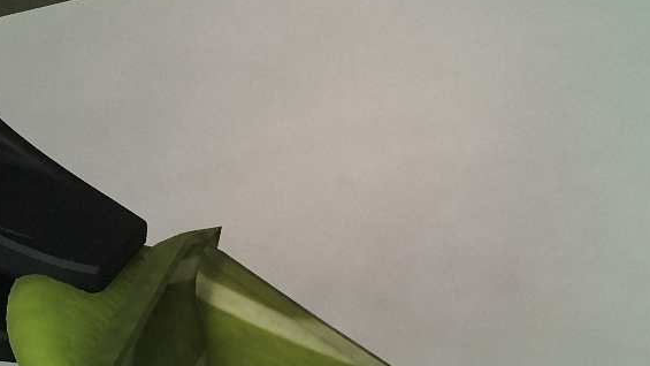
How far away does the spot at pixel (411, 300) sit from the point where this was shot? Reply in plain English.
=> Looking through the camera, the spot at pixel (411, 300) is about 34.2 in away.
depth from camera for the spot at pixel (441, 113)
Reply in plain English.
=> Looking through the camera, the spot at pixel (441, 113) is about 38.3 in away.
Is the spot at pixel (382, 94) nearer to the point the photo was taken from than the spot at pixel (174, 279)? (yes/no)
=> No
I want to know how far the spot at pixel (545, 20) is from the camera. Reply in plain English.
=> In camera coordinates, the spot at pixel (545, 20) has a depth of 39.5 in.
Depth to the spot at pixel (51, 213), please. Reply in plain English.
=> The spot at pixel (51, 213) appears at a camera distance of 13.5 in.
